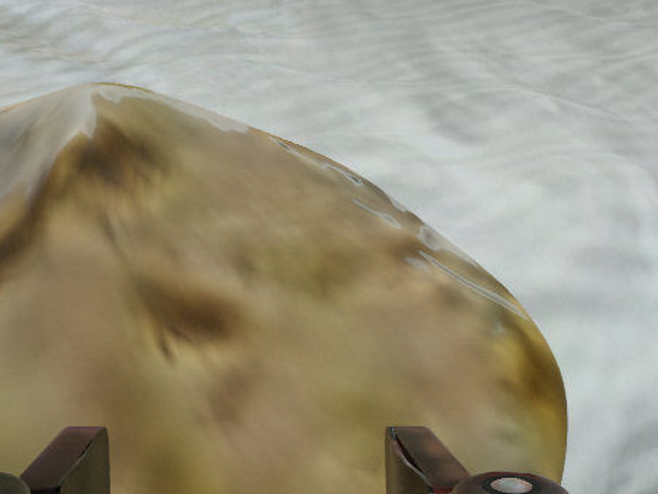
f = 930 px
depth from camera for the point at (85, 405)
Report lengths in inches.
6.1 in

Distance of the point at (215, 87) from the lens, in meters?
0.529 m

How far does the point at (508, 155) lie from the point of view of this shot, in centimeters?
47.5 cm

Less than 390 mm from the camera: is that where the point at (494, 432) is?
Yes

